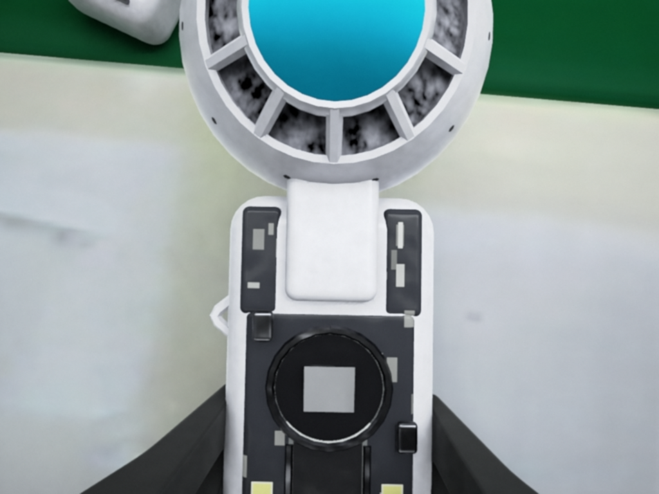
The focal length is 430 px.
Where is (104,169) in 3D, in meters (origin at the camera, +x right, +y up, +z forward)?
(-0.085, 0.029, 0.163)

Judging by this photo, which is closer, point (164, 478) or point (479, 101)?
point (164, 478)

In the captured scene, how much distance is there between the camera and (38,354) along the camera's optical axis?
15.4cm

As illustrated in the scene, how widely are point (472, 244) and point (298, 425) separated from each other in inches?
3.87

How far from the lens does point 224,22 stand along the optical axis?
0.075 m

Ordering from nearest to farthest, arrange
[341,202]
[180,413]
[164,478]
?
[164,478] < [341,202] < [180,413]

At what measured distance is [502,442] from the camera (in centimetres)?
14.8

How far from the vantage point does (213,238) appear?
0.158 metres

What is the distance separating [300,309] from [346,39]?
5.0 centimetres

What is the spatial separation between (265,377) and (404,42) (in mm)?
66

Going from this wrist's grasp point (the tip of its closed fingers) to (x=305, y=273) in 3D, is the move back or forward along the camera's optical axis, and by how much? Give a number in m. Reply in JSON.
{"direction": "back", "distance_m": 0.021}

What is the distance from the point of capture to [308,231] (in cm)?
8.6

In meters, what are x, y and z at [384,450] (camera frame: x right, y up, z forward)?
(0.011, -0.041, 0.087)

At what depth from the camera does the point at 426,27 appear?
6.8 cm

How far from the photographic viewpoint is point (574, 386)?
0.491ft

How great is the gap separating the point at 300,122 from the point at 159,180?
102 millimetres

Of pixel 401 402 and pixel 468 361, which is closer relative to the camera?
pixel 401 402

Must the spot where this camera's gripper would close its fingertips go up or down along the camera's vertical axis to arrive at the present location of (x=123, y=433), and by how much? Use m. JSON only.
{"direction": "down", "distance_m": 0.025}

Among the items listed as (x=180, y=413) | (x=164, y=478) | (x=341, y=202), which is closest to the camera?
(x=164, y=478)

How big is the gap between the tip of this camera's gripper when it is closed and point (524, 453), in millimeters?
84

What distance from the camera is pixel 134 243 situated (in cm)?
15.9

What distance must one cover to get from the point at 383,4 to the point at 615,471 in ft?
0.537

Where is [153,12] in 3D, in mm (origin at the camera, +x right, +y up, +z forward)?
(-65, 87, 161)

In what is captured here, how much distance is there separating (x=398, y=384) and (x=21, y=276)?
14.6cm

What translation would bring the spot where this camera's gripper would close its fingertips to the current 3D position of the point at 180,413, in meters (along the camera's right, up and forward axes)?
(-0.052, -0.019, 0.044)

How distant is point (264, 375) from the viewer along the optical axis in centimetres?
8.7
